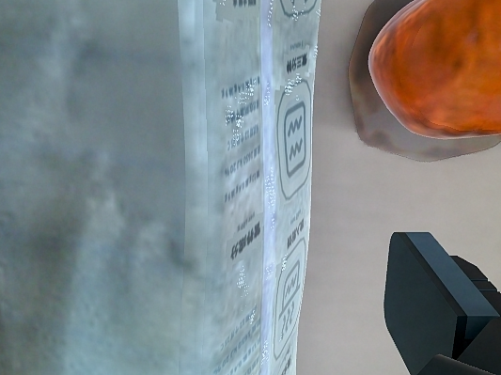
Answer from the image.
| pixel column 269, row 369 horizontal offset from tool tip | right: 2.7 cm |
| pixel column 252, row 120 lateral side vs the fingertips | right |
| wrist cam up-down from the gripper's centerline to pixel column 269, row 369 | down: 7.2 cm |
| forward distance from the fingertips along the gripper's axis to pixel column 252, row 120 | 4.8 cm |
